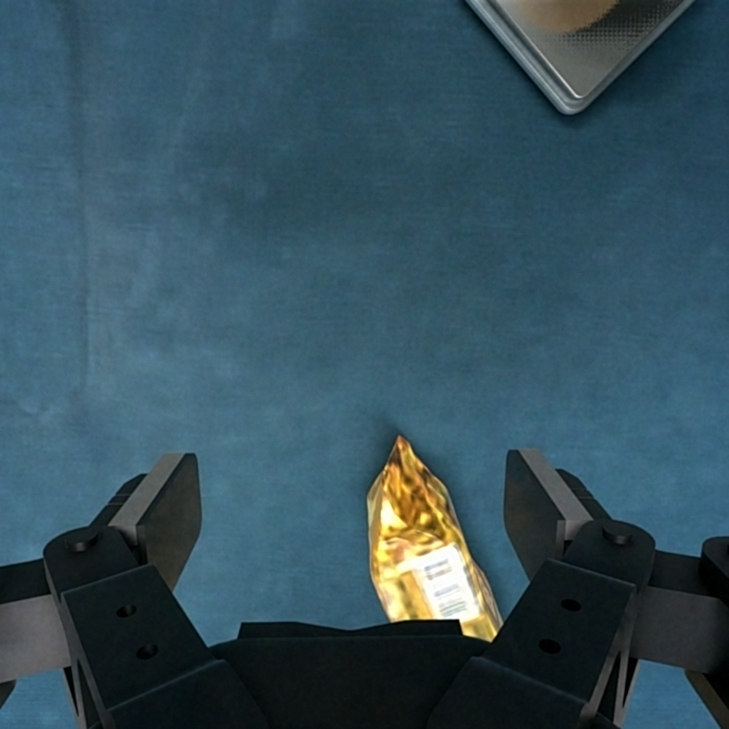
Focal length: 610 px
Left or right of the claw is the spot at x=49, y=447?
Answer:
left
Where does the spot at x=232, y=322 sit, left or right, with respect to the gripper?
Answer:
left
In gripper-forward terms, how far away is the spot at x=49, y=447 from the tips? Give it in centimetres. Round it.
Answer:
15 centimetres
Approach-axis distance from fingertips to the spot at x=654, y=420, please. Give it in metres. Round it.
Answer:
0.15 metres
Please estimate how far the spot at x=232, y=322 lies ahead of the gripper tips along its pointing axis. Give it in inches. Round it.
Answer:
6 inches
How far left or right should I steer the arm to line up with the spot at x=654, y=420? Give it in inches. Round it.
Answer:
right: 6 inches
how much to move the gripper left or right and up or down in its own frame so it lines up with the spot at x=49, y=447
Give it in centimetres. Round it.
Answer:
left: 16 centimetres, then down: 5 centimetres
